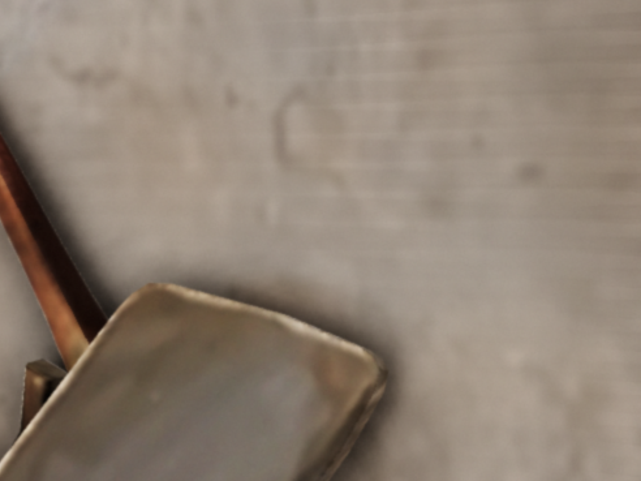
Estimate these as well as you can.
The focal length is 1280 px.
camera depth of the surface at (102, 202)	29.0 cm
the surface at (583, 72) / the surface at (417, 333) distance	6.2 cm
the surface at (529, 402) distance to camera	24.9 cm
